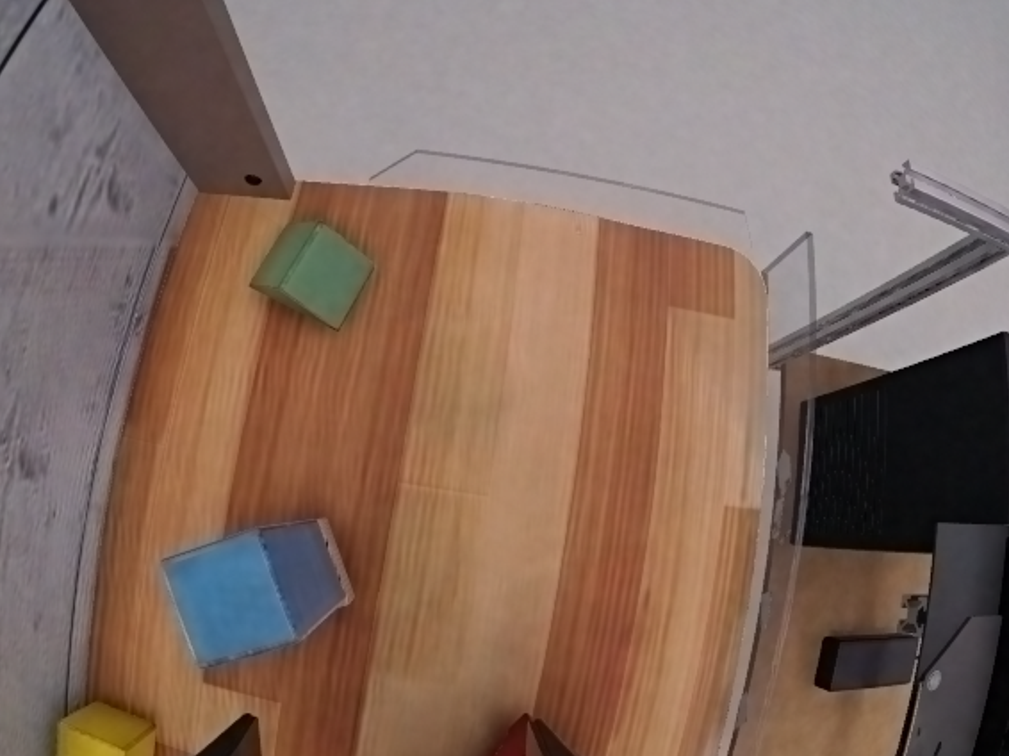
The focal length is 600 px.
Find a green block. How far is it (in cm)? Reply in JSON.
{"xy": [323, 293], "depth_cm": 20.6}
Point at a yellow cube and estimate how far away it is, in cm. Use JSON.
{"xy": [90, 740], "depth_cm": 15.5}
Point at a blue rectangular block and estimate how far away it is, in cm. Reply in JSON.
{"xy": [282, 591], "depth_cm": 12.5}
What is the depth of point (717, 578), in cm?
19.2
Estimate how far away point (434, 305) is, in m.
0.215
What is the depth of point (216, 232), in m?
0.223
